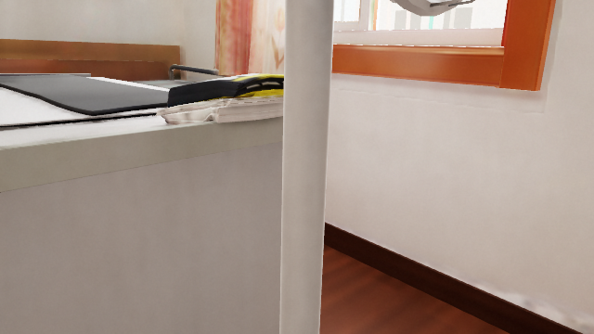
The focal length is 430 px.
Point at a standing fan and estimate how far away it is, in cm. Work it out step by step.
Location: (313, 123)
Edge pixels: (282, 166), (327, 167)
Size in the image = sqrt((327 - 282)^2 + (167 - 166)^2) = 45 px
Actual size: about 3.2 cm
Depth = focal length * actual size / size in the image = 430 * 3.2 / 45 = 30.6 cm
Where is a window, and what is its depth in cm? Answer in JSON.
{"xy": [456, 52], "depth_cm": 126.0}
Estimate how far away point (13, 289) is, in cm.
37.1
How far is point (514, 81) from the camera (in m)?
1.157
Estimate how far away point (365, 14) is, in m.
1.588
